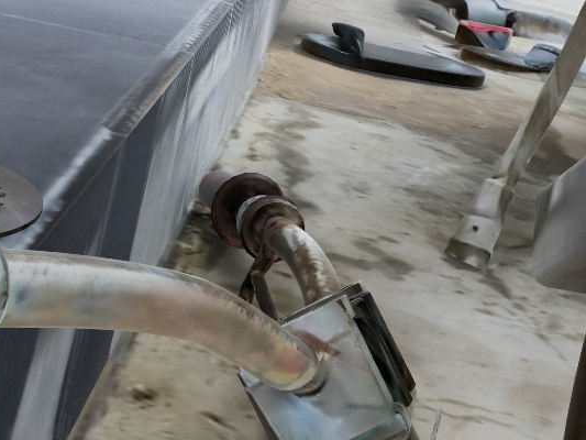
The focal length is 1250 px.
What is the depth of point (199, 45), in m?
0.80
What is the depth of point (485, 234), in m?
1.02
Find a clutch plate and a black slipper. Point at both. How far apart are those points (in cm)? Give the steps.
Clutch plate: at (18, 198), depth ≈ 47.0 cm
Black slipper: at (385, 63), depth ≈ 168.7 cm
Gap across the image ≈ 25.6 cm
Depth gap = 168.7 - 47.0 = 121.7 cm
Straight-line distance = √(gap across the image² + depth gap²) = √(25.6² + 121.7²) = 124.4 cm
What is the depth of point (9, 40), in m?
0.71
